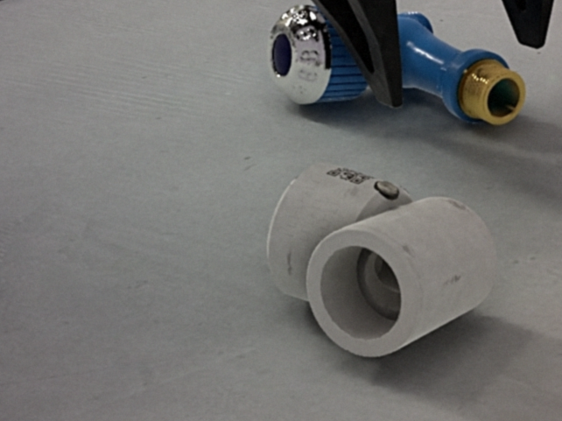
[request] Distance between the blue water faucet at (486, 89) and the pipe fitting at (401, 281) please
(Unit: cm) Spell it out.
[reply] nineteen centimetres
[request] What depth would a depth sensor at the camera report for the blue water faucet at (486, 89), in cm? Spell it out.
[reply] fifty-three centimetres
[request] Could you estimate how far the pipe fitting at (401, 281) is from the camera, in cm? Spell it out.
[reply] thirty-six centimetres
[request] Tell me by how much the spot at (240, 46) is farther from the camera than the spot at (300, 296). (Unit: cm) Spell it out.
[reply] twenty-six centimetres
[request] How far does the spot at (462, 177) lie from the point of view of this shot, in cm? Spell it out.
[reply] fifty-one centimetres
[request] Estimate the distance between the camera and the spot at (287, 6). (Unit: cm) Spell it out.
[reply] seventy-three centimetres
